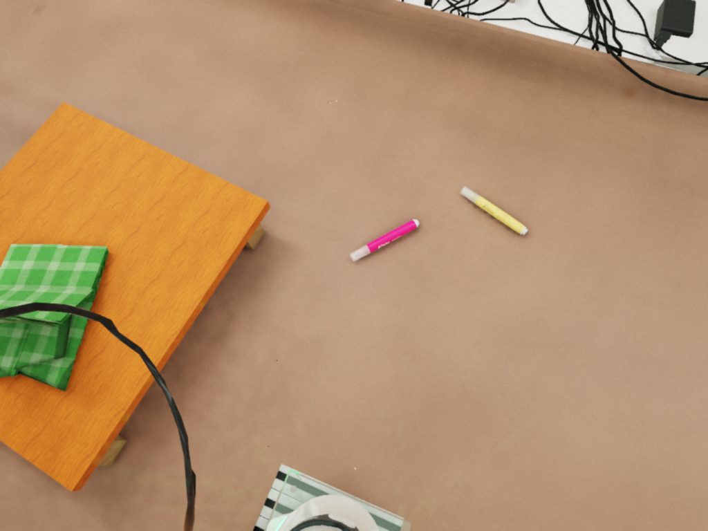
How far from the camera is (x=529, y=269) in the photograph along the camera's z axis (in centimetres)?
78.5

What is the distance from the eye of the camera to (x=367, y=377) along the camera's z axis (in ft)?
2.419

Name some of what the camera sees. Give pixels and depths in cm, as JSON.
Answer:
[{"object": "yellow pen", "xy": [487, 205], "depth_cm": 81.3}, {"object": "pink pen", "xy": [395, 235], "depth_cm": 80.3}]

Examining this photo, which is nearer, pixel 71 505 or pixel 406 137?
pixel 71 505

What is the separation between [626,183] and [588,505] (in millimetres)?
543

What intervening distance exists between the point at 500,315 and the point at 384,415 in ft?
0.817

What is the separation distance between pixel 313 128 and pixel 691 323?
2.420ft

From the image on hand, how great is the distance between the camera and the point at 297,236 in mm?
829

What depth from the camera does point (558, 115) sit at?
2.916 ft

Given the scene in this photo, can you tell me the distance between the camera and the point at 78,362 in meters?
0.665

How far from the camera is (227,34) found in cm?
100.5

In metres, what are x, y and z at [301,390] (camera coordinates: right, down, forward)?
(-0.084, 0.199, 0.736)

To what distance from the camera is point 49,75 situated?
991mm

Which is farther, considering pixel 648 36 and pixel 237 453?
pixel 648 36

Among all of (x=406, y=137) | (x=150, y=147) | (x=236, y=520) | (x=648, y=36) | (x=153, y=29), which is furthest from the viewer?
(x=153, y=29)

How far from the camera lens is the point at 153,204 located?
75.1 centimetres

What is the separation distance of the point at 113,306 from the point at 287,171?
1.262 ft

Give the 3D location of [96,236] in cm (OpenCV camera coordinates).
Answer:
(-41.0, -4.6, 73.6)
